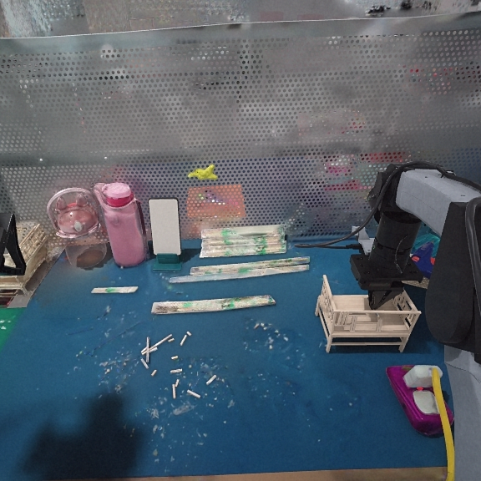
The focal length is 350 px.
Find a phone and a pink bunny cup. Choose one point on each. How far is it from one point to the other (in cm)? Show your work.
Phone: at (168, 233), depth ≈ 85.7 cm
Pink bunny cup: at (83, 239), depth ≈ 84.2 cm
Gap in the image plane ≈ 20.3 cm
Depth gap = 85.7 - 84.2 = 1.5 cm
Distance = sqrt(gap in the image plane^2 + depth gap^2) = sqrt(20.3^2 + 1.5^2) = 20.4 cm
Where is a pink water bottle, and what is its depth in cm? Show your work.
Location: (124, 241)
Opposite edges: (106, 227), (142, 215)
Size in the image = sqrt((142 - 106)^2 + (227 - 215)^2) = 38 px
Real size ≈ 9.2 cm
Depth = focal length * real size / size in the image = 350 * 9.2 / 38 = 84.7 cm
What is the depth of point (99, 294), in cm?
81.3
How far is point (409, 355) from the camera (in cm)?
64.4
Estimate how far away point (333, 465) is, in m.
0.50
